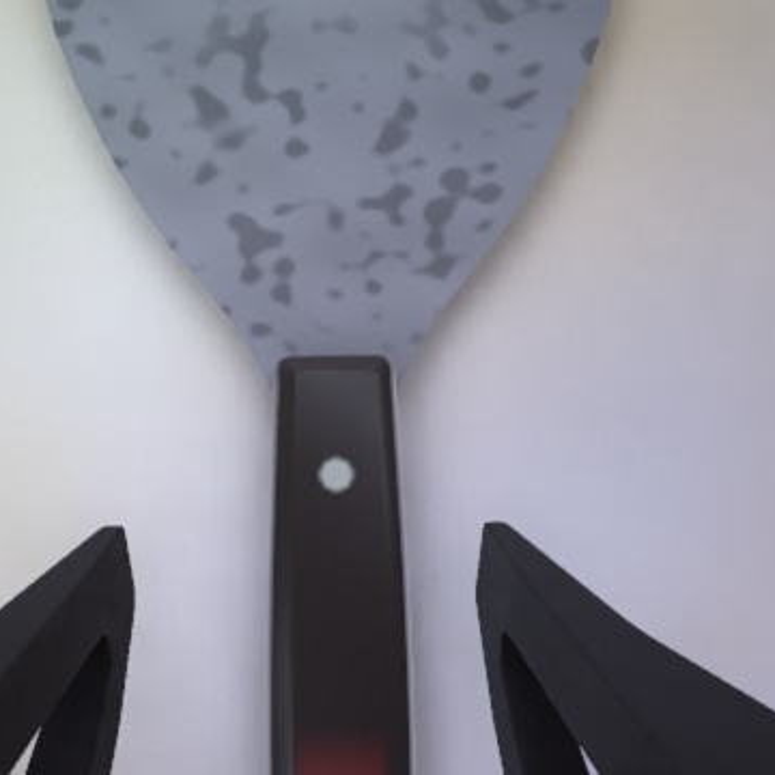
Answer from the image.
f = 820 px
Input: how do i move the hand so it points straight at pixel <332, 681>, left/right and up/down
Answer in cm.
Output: Right: 0.5 cm and down: 3.7 cm
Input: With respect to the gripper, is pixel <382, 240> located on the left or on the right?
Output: Right
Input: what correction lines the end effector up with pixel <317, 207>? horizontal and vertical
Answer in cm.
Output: Right: 0.2 cm and up: 2.9 cm
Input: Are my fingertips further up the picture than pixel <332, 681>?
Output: Yes
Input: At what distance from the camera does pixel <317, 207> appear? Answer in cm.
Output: Roughly 15.8 cm
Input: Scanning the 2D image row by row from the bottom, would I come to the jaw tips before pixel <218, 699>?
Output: No
